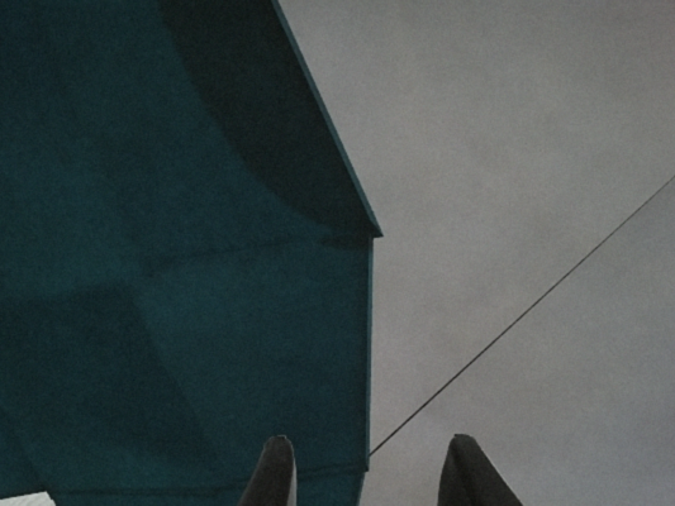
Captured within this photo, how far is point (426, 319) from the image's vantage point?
1.752 ft

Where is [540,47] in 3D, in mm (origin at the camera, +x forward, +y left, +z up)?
(414, -144, 147)

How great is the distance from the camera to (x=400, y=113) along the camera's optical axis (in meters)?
0.45

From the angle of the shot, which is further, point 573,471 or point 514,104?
point 573,471

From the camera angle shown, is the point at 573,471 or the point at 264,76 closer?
the point at 264,76

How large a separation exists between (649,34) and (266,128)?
0.36m

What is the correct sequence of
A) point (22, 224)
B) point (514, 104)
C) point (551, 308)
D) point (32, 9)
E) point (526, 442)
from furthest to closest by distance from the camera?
point (526, 442) → point (551, 308) → point (514, 104) → point (22, 224) → point (32, 9)

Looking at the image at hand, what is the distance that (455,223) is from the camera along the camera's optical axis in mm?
486

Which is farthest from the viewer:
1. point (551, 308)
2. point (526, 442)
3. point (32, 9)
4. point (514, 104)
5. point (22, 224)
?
point (526, 442)

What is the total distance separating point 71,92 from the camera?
0.485 ft

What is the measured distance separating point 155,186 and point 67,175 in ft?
0.08

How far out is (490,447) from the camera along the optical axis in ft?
1.95

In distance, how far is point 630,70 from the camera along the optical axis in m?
0.41

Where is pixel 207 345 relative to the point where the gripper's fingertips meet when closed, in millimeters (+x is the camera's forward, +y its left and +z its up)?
(46, 46, 20)

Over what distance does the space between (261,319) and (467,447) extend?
0.07m

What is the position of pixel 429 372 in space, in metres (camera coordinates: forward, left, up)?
(0.561, -0.089, -0.116)

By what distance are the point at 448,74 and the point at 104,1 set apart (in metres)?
0.33

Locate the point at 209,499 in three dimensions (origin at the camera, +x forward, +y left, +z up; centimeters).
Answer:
(19.6, 4.3, -8.3)

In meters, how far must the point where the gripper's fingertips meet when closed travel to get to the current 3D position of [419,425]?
0.49

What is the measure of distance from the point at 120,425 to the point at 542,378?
445 millimetres

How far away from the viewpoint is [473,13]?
1.350 feet

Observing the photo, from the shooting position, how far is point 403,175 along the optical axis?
47.5 cm

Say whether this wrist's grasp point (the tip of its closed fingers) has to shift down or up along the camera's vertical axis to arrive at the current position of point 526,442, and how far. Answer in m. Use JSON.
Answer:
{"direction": "down", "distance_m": 0.142}

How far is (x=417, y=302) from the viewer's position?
0.53 meters

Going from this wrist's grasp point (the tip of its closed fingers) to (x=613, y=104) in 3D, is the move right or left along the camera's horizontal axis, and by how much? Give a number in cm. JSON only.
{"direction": "right", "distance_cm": 19.4}

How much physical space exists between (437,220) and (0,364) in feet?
1.18
